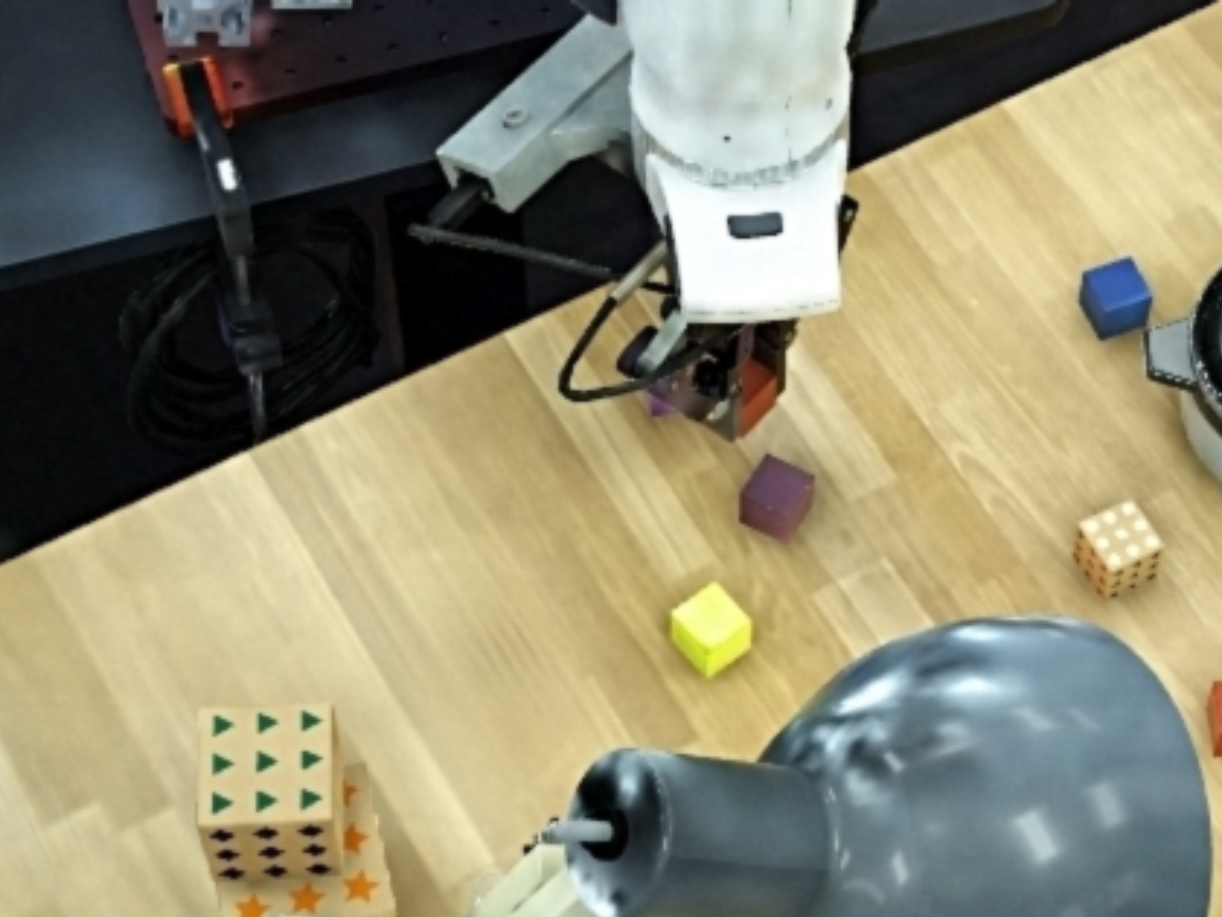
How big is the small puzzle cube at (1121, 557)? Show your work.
Physical size ≈ 3.9 cm
Endpoints: (1099, 512), (1136, 587)
Size in the image = sqrt((1136 - 1099)^2 + (587 - 512)^2) = 84 px
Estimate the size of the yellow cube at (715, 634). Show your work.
Physical size ≈ 3.4 cm
Endpoints: (686, 602), (736, 657)
Size in the image = sqrt((736 - 686)^2 + (657 - 602)^2) = 74 px
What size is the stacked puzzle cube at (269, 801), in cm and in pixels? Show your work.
Physical size ≈ 7.2 cm
Endpoints: (269, 705), (269, 879)
Size in the image = 879 - 705 = 174 px
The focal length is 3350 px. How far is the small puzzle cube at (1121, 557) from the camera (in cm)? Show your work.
Distance = focal length * physical size / size in the image = 3350 * 3.9 / 84 = 155.5 cm
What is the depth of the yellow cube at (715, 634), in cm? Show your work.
Distance = focal length * physical size / size in the image = 3350 * 3.4 / 74 = 153.9 cm
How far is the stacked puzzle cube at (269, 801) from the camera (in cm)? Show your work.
Distance = focal length * physical size / size in the image = 3350 * 7.2 / 174 = 138.6 cm
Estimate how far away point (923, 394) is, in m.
1.586
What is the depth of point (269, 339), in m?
1.619
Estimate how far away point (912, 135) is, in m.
2.593
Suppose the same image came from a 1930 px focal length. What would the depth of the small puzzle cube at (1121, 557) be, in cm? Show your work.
Distance = focal length * physical size / size in the image = 1930 * 3.9 / 84 = 89.6 cm
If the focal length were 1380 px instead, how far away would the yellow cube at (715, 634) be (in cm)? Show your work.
Distance = focal length * physical size / size in the image = 1380 * 3.4 / 74 = 63.4 cm
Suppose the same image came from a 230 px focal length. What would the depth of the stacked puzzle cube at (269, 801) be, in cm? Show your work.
Distance = focal length * physical size / size in the image = 230 * 7.2 / 174 = 9.5 cm
